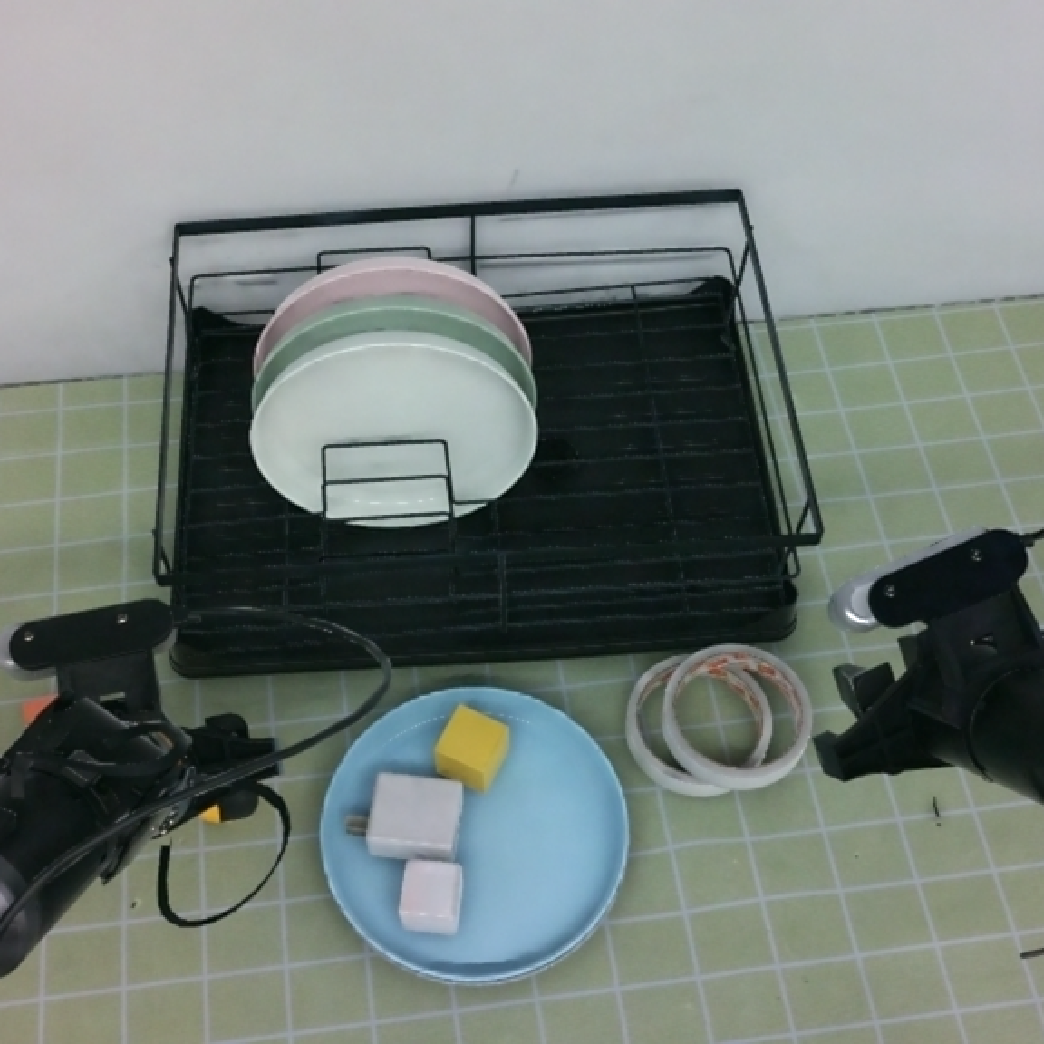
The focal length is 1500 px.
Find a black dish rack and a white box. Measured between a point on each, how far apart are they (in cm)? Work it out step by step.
Black dish rack: pixel (638, 441), depth ≈ 107.3 cm
White box: pixel (401, 827), depth ≈ 88.2 cm
Difference across the image ≈ 28.5 cm
Depth difference = 107.3 − 88.2 = 19.1 cm
Straight-line distance = √(difference across the image² + depth difference²) = √(28.5² + 19.1²) = 34.3 cm
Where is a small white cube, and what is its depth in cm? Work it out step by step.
Pixel: (425, 881)
Opposite edges: (427, 931), (435, 861)
Size in pixels = √((435 − 427)² + (931 − 861)²) = 70 px
Physical size ≈ 4.0 cm
Distance from the camera = focal length × physical size ÷ size in pixels = 1500 × 4.0 ÷ 70 = 85.7 cm
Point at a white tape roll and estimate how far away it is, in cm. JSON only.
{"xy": [671, 776], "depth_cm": 92.4}
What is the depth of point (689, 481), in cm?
105.3
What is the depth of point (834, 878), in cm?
90.7
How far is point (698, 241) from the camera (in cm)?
110.9
